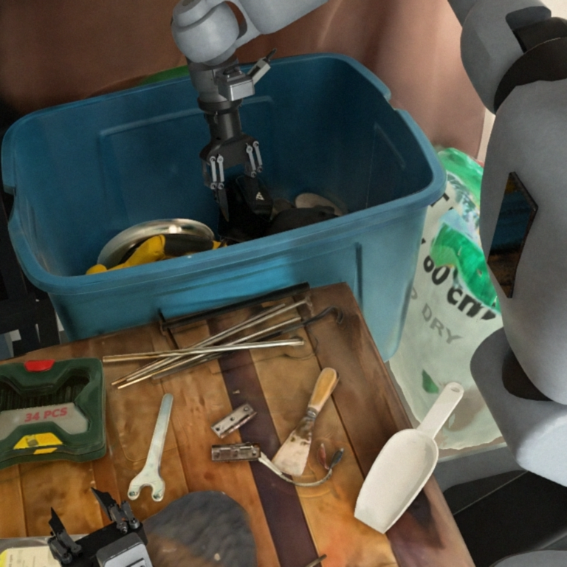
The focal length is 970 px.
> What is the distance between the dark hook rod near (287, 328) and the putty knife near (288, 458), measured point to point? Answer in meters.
Roughly 0.22m.
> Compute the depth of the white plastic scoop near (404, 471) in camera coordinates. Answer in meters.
That's 1.29m.
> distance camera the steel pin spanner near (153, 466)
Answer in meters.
About 1.28m.
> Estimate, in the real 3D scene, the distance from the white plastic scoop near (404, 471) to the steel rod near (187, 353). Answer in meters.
~0.35m
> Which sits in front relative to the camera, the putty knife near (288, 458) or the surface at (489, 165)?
It's the surface at (489, 165).
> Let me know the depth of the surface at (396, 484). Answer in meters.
The surface at (396, 484) sits about 1.27m away.
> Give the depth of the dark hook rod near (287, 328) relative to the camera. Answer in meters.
Roughly 1.44m from the viewpoint.
